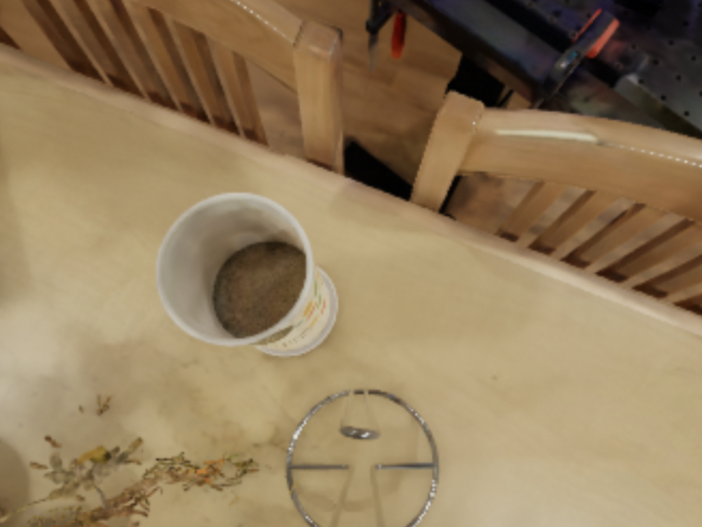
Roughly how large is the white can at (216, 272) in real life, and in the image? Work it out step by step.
Real size ≈ 9.3 cm
Endpoints: (156, 272), (318, 272)
Size in pixels = 318 - 156 = 162 px
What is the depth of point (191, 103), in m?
0.549
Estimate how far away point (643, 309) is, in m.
0.431
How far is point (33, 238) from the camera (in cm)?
44.1
